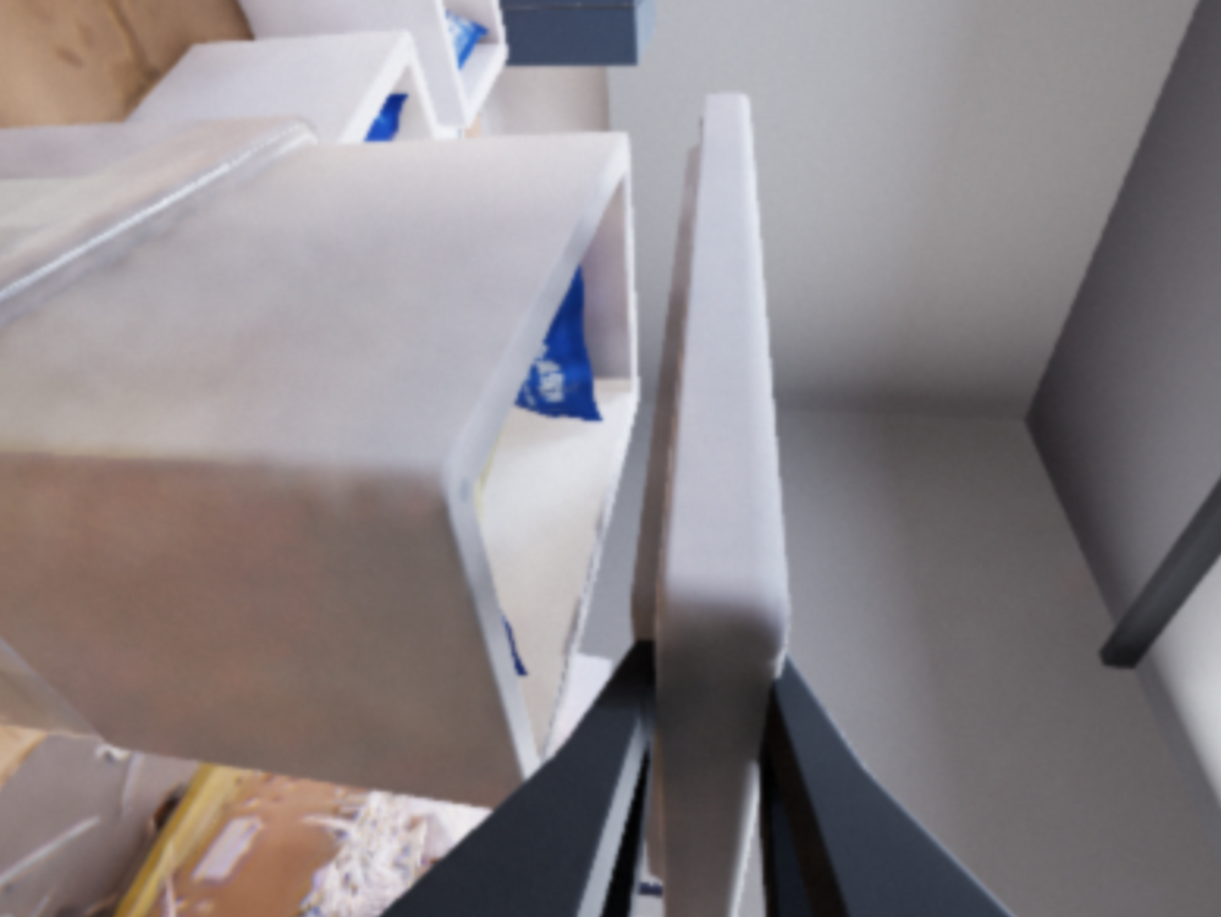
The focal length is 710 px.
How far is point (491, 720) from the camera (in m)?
0.192
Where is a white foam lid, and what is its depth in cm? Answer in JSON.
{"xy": [720, 403], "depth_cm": 12.0}
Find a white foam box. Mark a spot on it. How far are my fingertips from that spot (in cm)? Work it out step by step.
Where the fingertips would meet: pixel (708, 673), depth ≈ 11.3 cm
White foam box: pixel (318, 331), depth ≈ 18.7 cm
Ahead = object depth - fingertip depth = 18.7 - 11.3 = 7.4 cm
Right of the fingertips ≈ -9.6 cm
Down from the fingertips ≈ -7.4 cm
Straight-line distance = √(ahead² + right² + down²) = √(7.4² + (-9.6)² + (-7.4)²) = 14.2 cm
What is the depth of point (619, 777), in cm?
7.3
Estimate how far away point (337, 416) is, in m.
0.156
